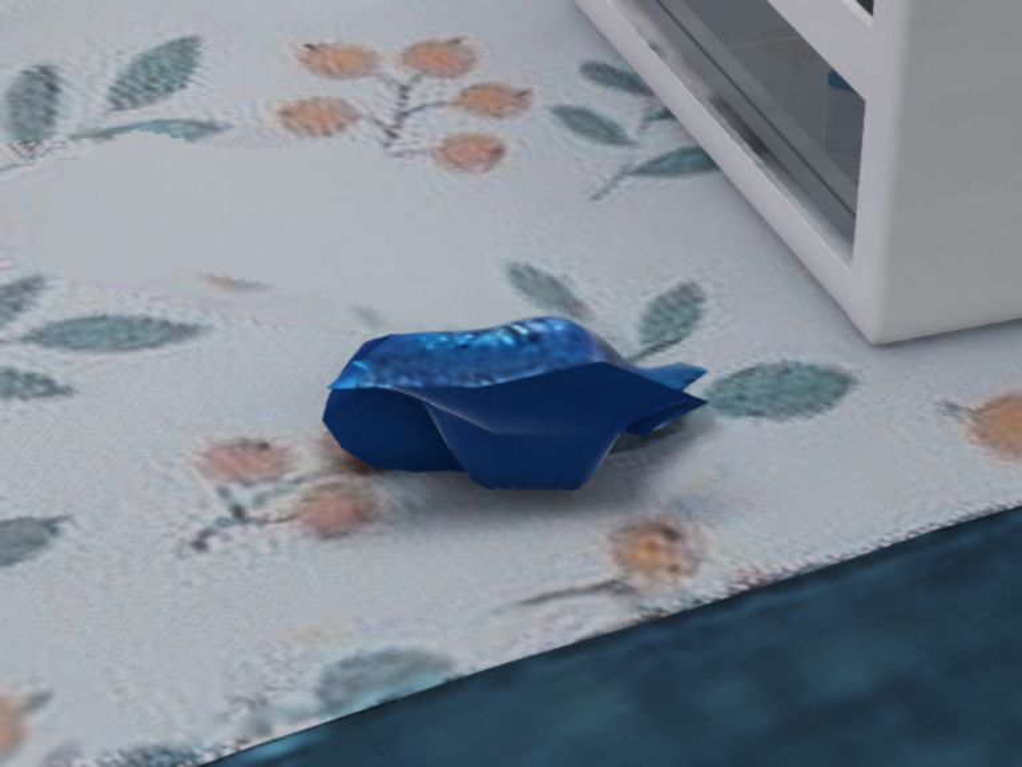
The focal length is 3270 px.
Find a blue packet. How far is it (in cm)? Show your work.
Location: (414, 408)
Edges: (327, 399), (703, 405)
Size in the image = sqrt((703 - 327)^2 + (405 - 399)^2) = 376 px
Physical size ≈ 8.1 cm
Depth = focal length * physical size / size in the image = 3270 * 8.1 / 376 = 70.4 cm
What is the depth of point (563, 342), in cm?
68.8
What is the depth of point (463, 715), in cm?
64.3
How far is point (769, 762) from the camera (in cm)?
63.2
